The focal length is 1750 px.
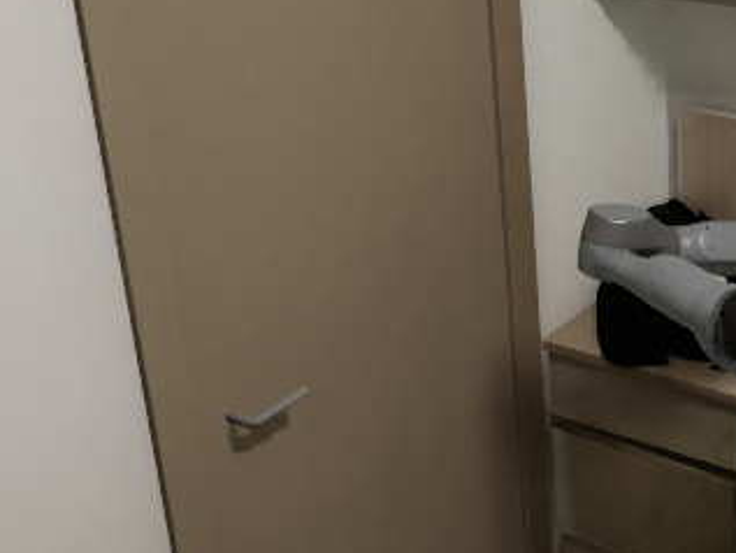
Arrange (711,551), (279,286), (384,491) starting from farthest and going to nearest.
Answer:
(711,551)
(384,491)
(279,286)

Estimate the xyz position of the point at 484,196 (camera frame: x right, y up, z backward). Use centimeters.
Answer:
(21.1, 14.6, -318.2)

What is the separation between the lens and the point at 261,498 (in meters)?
2.88

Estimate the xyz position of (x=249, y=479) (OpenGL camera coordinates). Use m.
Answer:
(-0.193, -0.331, -2.846)

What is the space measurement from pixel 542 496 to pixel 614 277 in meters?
0.91

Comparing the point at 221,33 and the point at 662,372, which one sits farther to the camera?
the point at 662,372

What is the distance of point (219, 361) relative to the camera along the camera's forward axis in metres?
2.73

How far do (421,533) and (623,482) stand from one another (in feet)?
1.51

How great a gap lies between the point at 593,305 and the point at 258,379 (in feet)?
3.25

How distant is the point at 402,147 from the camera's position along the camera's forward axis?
2.97m

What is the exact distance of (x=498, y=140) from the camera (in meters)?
3.18

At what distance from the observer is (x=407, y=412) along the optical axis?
3143 millimetres

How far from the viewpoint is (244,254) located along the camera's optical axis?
2.72 m

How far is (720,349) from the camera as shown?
8.459 feet

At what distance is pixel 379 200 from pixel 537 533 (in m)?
0.95

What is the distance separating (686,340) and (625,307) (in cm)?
16.1

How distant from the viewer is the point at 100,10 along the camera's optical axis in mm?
2379

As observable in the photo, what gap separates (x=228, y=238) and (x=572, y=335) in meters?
1.00

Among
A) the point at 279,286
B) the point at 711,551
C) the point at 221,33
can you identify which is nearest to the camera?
the point at 221,33

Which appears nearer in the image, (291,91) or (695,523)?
(291,91)

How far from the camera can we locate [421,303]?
3105 mm

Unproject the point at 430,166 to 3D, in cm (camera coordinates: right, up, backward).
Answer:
(10.9, 19.1, -304.0)

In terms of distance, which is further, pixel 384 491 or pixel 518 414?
pixel 518 414
